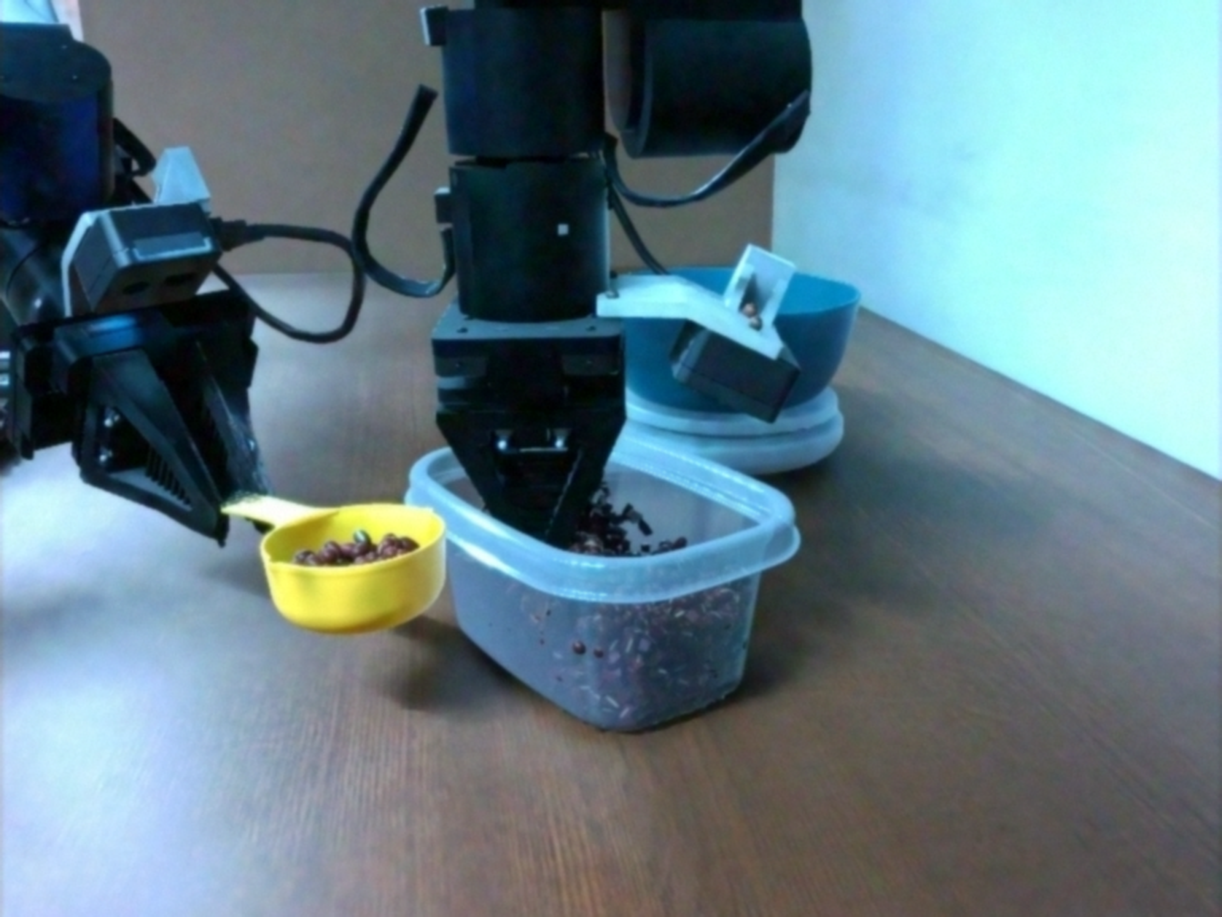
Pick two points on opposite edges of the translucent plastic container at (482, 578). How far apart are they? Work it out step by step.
Actual size ~ 14.5 cm
Opposite edges: (410, 486), (749, 635)
Apparent size = sqrt((749 - 410)**2 + (635 - 486)**2) = 370 px
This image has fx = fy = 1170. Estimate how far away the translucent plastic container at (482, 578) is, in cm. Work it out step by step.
Distance from the camera = focal length * actual size / apparent size = 1170 * 14.5 / 370 = 45.9 cm
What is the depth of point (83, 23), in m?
1.319
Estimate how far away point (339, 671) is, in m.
0.479
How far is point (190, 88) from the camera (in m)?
1.357
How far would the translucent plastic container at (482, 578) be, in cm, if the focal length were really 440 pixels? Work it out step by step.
Distance from the camera = focal length * actual size / apparent size = 440 * 14.5 / 370 = 17.2 cm
